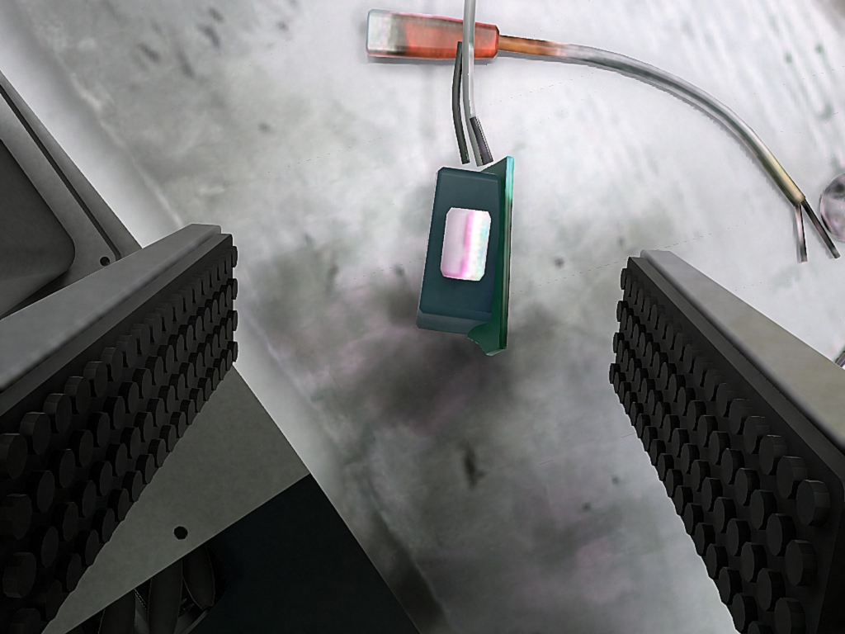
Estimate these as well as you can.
(1) I need to know whether the surface at (472, 95) is less than 69 mm from the hand's fingertips. (Y/N)
Solution: Y
(2) Tell me which is closer to the gripper: the green board seen at (479, 270) or the surface at (374, 24).
Solution: The green board seen at (479, 270) — that one's closer.
(3) Would you need to slide right to line up with the surface at (688, 88)? (Y/N)
Solution: Y
(4) Which way in the onboard image, up or down, gets the tool pointing at the surface at (688, 88)?
Solution: Should be up.
(5) How far ahead along the tool axis is the surface at (688, 88) from the TCP?
Solution: 48 mm.
